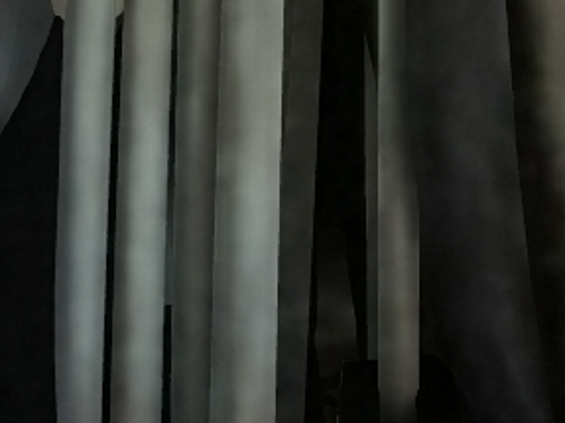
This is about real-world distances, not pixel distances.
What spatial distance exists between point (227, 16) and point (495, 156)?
0.152 ft

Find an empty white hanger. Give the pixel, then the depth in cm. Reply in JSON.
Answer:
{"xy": [256, 386], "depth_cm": 9.0}

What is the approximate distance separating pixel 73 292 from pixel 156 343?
14 millimetres

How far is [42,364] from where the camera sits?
8.8cm

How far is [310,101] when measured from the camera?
0.18 meters

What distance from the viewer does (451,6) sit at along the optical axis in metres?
0.09

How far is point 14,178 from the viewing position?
3.41 inches

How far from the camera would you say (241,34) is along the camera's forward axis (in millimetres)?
92

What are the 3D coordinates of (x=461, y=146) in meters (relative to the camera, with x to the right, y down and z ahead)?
(0.028, -0.010, 0.090)

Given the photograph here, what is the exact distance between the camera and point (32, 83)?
0.09 meters

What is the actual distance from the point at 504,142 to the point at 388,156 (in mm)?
21

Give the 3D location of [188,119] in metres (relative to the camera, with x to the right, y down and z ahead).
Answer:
(-0.014, -0.015, 0.097)

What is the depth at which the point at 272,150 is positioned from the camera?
9.2cm

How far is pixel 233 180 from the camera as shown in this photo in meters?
0.09
